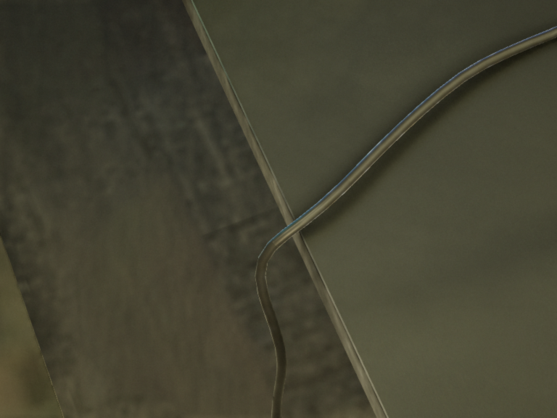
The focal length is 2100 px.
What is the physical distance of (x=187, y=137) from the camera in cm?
226.5

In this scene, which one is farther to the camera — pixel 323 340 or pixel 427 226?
pixel 323 340

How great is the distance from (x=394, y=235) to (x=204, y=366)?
2.555 ft

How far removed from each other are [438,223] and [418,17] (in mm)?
165

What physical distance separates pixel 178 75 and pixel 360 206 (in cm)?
93.6

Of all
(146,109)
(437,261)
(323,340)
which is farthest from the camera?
(146,109)

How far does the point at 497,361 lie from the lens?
1336 mm

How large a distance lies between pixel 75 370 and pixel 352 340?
0.833 meters

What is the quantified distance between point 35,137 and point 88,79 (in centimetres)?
9.1

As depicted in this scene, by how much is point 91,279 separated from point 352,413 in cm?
30.9

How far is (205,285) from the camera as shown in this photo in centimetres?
217.7

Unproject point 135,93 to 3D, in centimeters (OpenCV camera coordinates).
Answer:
(-15.6, -12.5, 229.4)

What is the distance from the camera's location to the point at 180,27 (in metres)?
2.334

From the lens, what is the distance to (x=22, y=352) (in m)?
2.022

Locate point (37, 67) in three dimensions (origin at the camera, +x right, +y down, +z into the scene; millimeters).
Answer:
(-265, -155, 2314)

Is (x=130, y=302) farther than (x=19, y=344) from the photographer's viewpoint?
Yes

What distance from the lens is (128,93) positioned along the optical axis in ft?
7.528

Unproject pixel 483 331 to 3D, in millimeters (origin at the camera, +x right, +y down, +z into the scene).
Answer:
(131, 78, 1346)

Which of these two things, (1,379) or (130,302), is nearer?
(1,379)

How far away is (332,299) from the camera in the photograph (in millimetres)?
1360

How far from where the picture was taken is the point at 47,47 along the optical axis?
2.327 metres

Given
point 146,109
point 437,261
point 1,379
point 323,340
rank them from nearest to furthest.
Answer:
1. point 437,261
2. point 1,379
3. point 323,340
4. point 146,109

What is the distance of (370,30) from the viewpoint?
146.2 centimetres
